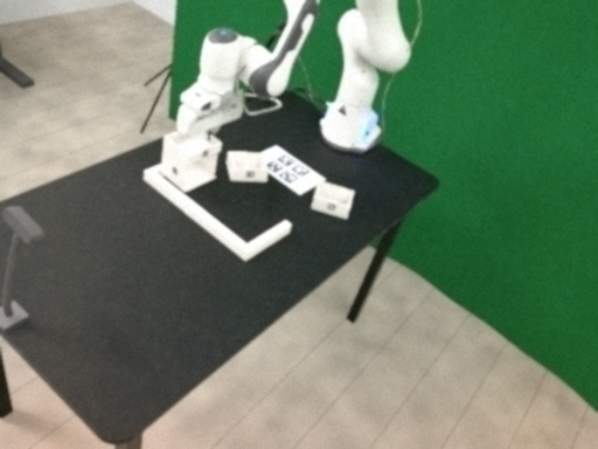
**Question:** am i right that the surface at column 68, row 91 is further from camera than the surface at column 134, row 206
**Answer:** Yep.

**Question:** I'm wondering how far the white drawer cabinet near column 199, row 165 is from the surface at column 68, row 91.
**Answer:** 1.88 m.

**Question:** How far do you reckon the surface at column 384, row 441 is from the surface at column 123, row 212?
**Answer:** 1.19 m.

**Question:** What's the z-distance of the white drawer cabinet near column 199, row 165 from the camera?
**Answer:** 1.56 m.

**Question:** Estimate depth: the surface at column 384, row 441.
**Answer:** 1.91 m.

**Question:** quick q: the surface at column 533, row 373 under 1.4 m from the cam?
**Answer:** Nope.

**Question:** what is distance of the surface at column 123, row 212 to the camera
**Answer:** 1.40 m.

